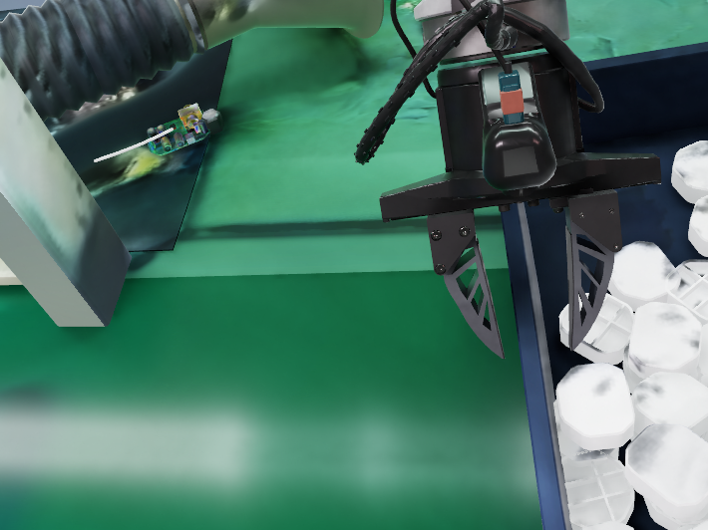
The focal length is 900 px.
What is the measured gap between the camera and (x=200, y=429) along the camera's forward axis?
60.8 centimetres

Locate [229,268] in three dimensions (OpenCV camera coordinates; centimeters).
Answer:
(-9.5, 0.3, 69.0)

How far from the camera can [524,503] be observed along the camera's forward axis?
0.531m

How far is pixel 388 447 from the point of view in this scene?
1.874 ft

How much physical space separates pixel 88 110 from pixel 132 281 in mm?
224

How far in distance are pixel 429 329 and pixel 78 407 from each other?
255 millimetres

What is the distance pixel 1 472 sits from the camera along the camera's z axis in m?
0.621

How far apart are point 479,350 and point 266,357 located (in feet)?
0.488

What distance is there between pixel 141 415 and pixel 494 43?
376mm

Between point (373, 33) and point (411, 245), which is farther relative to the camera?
point (373, 33)

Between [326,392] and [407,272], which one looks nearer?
[326,392]

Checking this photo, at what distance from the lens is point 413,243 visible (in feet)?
2.191

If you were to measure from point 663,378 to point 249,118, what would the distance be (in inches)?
17.04

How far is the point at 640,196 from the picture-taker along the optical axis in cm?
63.3

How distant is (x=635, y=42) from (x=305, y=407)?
0.414m

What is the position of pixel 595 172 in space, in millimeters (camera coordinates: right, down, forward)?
(127, -48, 473)

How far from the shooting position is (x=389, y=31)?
82.7cm

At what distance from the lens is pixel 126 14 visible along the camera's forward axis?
0.692 meters

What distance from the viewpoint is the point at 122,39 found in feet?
2.284

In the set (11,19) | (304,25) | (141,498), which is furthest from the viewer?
(304,25)

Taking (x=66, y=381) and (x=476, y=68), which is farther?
(x=66, y=381)

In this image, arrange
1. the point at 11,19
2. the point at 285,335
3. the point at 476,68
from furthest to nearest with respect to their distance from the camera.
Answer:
the point at 11,19, the point at 285,335, the point at 476,68

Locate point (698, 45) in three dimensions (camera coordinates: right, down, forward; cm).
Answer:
(23.5, -15.0, 61.5)
